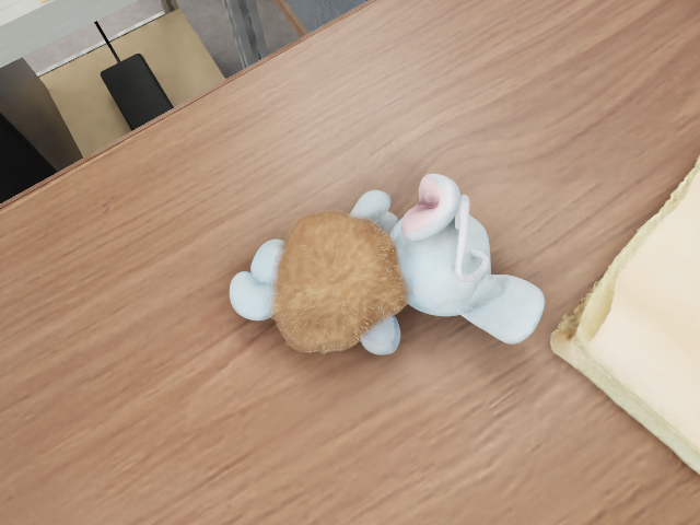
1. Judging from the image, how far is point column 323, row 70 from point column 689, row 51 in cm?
15 cm
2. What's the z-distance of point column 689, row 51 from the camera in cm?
It's roughly 25 cm from the lens.
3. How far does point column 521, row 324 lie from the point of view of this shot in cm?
Looks like 20 cm.
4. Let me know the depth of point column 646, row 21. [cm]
26 cm.
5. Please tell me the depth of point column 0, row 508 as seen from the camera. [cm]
That's 21 cm.
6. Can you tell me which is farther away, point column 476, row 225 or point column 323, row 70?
point column 323, row 70
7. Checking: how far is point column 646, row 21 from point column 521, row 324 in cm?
15 cm
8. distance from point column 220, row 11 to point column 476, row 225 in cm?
Straight line: 101 cm.
